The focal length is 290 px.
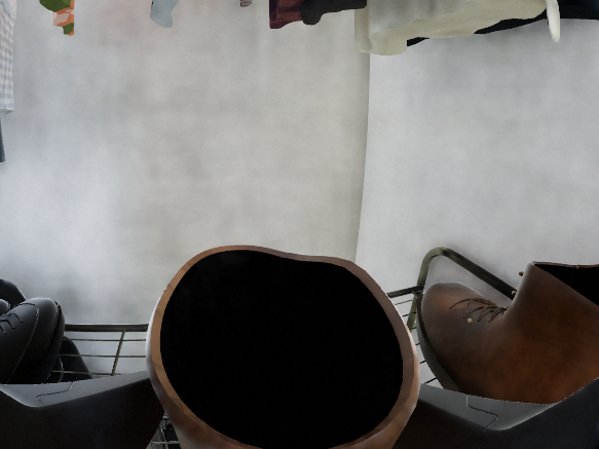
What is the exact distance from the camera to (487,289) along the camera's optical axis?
326 millimetres

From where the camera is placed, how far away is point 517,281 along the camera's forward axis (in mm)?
279

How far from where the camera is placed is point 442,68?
0.358 meters

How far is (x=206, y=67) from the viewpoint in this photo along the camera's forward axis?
0.457 metres

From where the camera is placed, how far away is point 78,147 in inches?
16.79

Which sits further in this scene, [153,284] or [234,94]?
[153,284]

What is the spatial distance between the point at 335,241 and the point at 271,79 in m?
0.384

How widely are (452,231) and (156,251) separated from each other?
551mm

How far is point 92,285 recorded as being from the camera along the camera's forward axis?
0.523m

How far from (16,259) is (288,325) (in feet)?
2.376

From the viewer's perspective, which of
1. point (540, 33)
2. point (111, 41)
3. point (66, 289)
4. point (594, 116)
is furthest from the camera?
point (66, 289)

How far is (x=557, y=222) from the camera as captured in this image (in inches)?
8.81

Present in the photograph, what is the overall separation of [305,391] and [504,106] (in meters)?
0.380

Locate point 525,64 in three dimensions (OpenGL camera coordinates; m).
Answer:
(0.266, 0.183, -0.225)

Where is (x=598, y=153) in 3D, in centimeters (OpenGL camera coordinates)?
(29.3, 6.6, -16.5)

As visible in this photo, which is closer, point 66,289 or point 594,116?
point 594,116

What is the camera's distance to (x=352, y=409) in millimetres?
92
